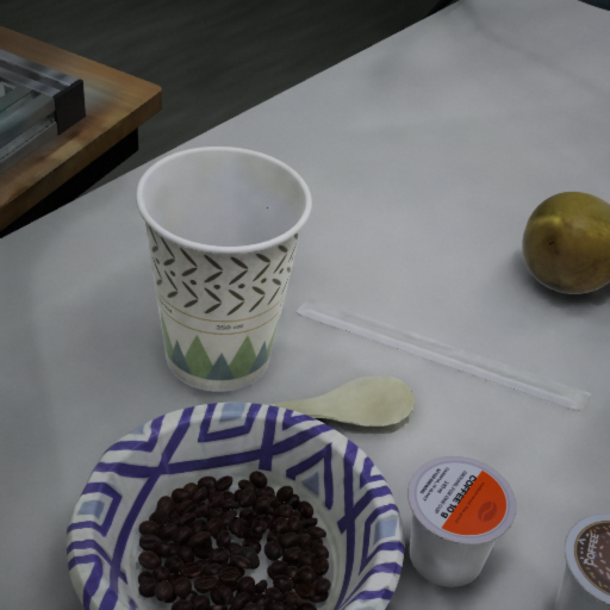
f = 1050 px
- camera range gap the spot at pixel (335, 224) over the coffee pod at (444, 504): 23 cm
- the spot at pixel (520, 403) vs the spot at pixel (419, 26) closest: the spot at pixel (520, 403)
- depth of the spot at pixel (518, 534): 53 cm
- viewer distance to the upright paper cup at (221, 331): 55 cm
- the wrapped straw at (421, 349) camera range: 62 cm
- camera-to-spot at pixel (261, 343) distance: 57 cm
